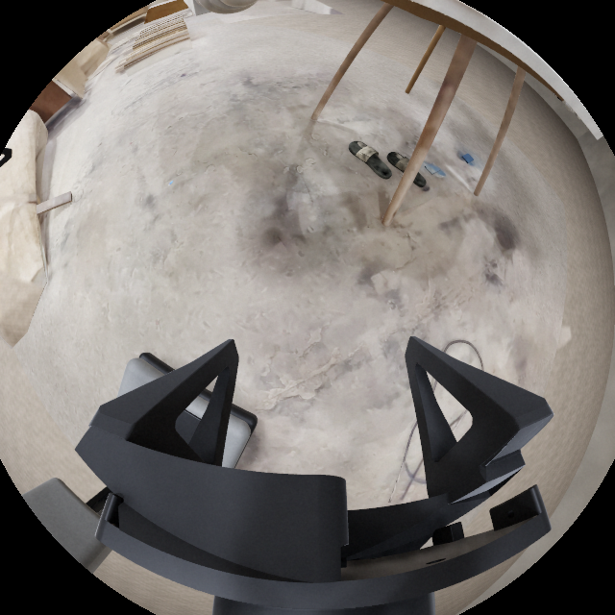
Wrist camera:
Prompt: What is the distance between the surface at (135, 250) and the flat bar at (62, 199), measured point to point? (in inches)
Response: Approximately 33 in.

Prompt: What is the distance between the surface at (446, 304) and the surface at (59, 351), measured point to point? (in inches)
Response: Approximately 76 in.

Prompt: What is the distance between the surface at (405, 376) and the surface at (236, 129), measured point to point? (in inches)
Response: Approximately 56 in.

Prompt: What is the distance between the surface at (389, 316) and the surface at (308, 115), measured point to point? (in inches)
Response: Approximately 44 in.

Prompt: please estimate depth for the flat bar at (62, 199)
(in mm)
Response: Depth: 761 mm.

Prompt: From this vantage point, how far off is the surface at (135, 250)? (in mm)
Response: 827 mm from the camera.

